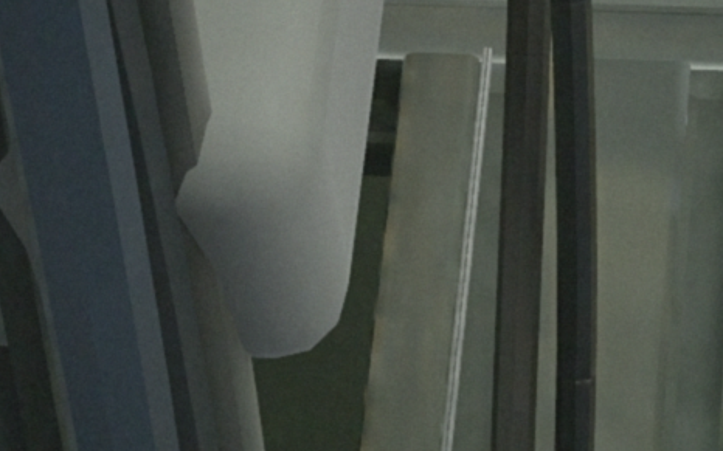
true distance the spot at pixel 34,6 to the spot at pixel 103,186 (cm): 2
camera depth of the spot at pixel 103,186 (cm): 33
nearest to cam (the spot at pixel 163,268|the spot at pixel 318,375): spot at pixel 163,268
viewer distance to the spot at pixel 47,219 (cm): 33
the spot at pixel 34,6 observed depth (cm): 31
